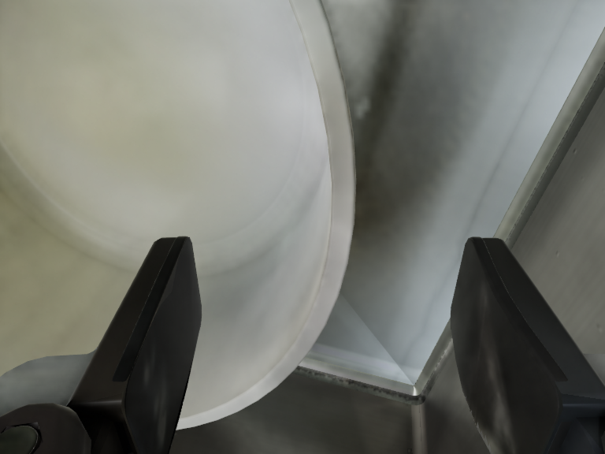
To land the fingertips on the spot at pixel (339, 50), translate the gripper 0.012 m right, 0.024 m up and 0.136 m forward.
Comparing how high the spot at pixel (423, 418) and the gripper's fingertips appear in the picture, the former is lower.
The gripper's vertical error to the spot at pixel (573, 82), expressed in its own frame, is 0.014 m up.
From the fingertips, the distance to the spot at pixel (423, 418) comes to 0.239 m.
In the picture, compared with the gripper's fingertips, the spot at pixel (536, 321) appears lower.
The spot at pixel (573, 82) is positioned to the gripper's right.
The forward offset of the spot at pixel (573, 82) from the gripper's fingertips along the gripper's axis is 0.114 m.
